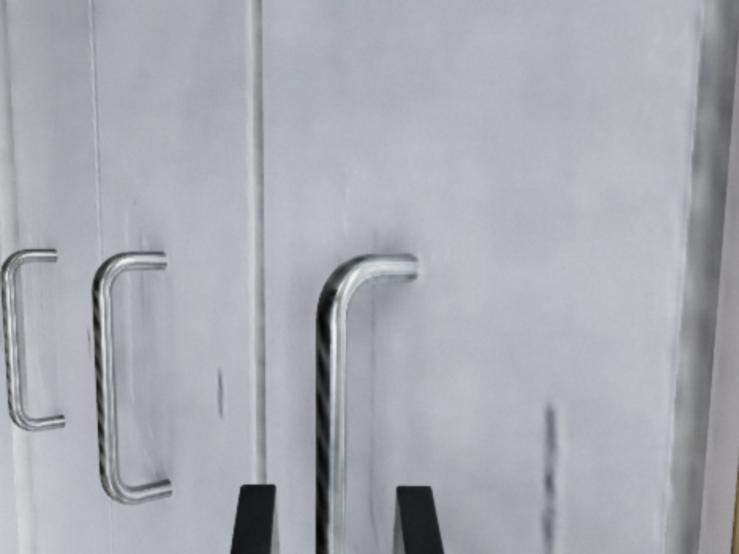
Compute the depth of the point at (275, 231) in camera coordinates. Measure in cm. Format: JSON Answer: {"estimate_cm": 22.2}
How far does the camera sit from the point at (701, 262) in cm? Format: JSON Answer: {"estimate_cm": 13.6}
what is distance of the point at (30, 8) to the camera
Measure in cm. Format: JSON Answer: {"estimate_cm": 39.5}
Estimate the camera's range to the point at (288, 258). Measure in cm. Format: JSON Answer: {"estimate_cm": 21.8}
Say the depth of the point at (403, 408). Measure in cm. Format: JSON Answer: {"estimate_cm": 18.2}
